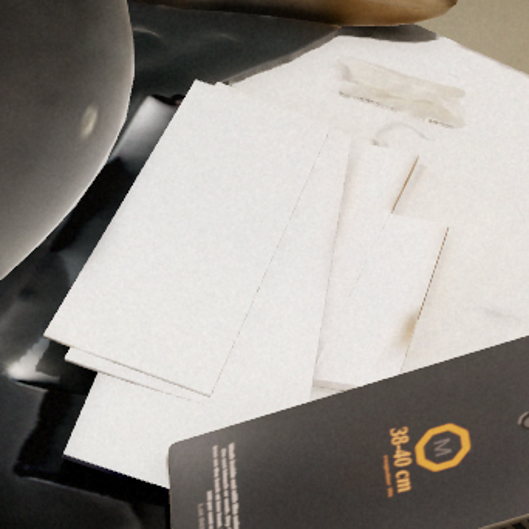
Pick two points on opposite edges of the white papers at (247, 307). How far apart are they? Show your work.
Physical size ~ 8.4 cm
Endpoints: (92, 252), (403, 364)
Size in the image = sqrt((403 - 92)**2 + (364 - 252)**2) = 331 px
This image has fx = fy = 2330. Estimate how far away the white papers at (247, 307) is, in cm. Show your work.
Distance from the camera = focal length * physical size / size in the image = 2330 * 8.4 / 331 = 59.1 cm
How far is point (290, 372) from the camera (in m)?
0.578
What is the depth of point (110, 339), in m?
0.564
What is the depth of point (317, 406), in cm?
52.8
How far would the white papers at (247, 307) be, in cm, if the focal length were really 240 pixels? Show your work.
Distance from the camera = focal length * physical size / size in the image = 240 * 8.4 / 331 = 6.1 cm
